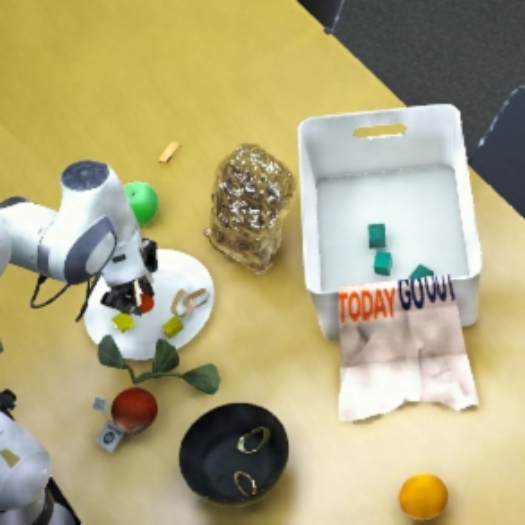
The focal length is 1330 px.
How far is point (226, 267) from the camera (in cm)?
237.3
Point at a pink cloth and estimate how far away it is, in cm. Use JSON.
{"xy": [398, 355], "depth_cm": 221.9}
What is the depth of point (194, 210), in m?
2.46
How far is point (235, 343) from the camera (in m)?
2.27
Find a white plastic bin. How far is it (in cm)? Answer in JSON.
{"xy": [425, 210], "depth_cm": 243.7}
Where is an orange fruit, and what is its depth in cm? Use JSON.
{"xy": [423, 506], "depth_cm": 202.6}
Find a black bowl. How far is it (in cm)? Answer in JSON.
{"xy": [208, 441], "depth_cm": 214.5}
